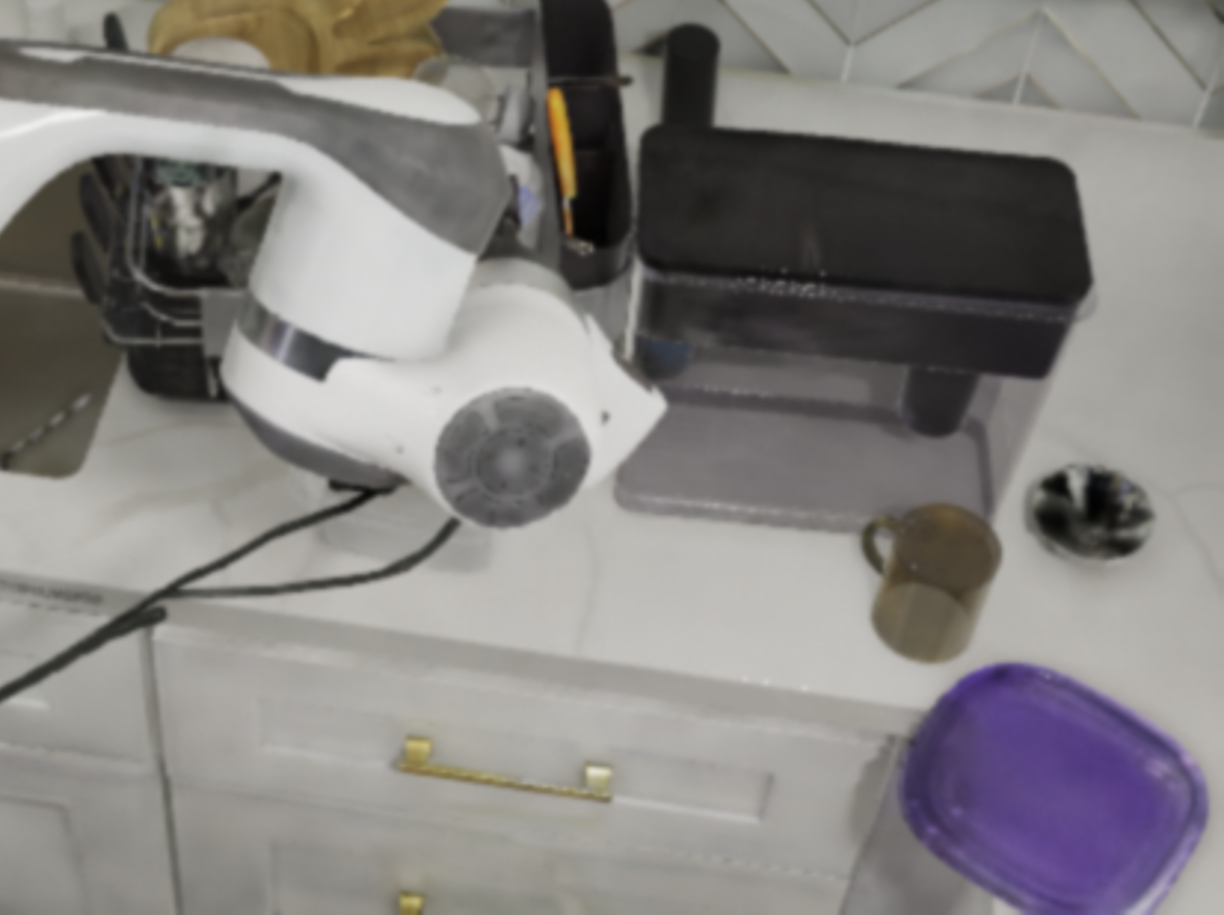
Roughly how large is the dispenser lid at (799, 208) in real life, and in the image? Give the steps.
True size ~ 28.2 cm
Edge pixels: (637, 195), (1084, 232)
Apparent size = sqrt((1084 - 637)**2 + (232 - 195)**2) = 449 px
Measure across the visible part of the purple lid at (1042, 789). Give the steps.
True size ~ 17.9 cm
Edge pixels: (925, 716), (1179, 875)
Apparent size = sqrt((1179 - 925)**2 + (875 - 716)**2) = 300 px
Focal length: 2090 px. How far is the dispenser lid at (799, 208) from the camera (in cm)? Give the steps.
Depth = focal length * true size / apparent size = 2090 * 28.2 / 449 = 131.3 cm
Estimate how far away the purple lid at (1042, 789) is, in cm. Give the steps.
Depth = focal length * true size / apparent size = 2090 * 17.9 / 300 = 124.7 cm
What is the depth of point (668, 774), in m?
1.500
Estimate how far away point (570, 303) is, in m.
1.044
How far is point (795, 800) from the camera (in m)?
1.494
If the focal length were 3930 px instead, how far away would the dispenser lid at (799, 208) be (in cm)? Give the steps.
Depth = focal length * true size / apparent size = 3930 * 28.2 / 449 = 246.8 cm
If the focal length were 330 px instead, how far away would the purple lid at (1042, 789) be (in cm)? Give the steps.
Depth = focal length * true size / apparent size = 330 * 17.9 / 300 = 19.7 cm
